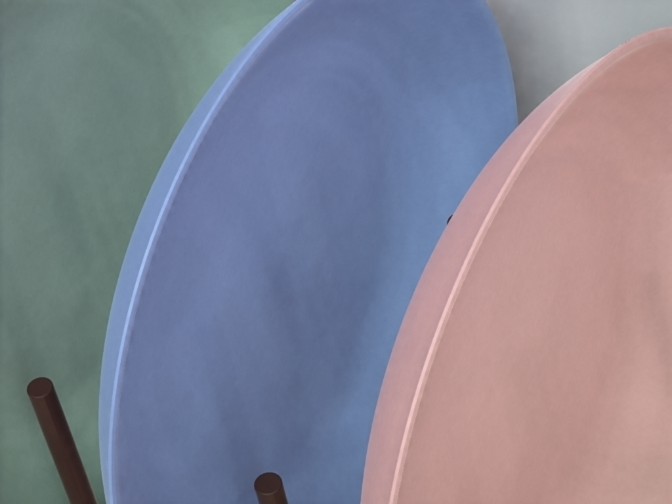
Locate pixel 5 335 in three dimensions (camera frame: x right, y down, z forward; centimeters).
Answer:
(-9.6, 2.4, 65.8)

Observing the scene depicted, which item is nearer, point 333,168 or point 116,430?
point 116,430

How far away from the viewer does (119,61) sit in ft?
2.19

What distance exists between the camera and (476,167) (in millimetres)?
682

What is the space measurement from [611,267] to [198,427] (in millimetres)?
122

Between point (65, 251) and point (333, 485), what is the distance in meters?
0.11

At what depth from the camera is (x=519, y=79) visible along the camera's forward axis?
737mm

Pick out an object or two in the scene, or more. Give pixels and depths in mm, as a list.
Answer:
- dark brown plate rack (79, 487): 655 mm

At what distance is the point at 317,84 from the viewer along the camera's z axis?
0.62m

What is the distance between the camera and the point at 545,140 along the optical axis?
0.56 m

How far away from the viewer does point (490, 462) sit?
23.49 inches

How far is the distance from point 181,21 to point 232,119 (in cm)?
10.6

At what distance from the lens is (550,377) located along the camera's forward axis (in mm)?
615

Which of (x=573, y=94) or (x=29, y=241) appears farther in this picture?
(x=29, y=241)

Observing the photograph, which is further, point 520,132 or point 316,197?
point 316,197

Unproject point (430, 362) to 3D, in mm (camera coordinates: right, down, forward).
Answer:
(21, 24, 495)

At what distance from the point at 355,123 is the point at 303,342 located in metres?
0.07

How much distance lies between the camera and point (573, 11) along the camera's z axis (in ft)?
2.31
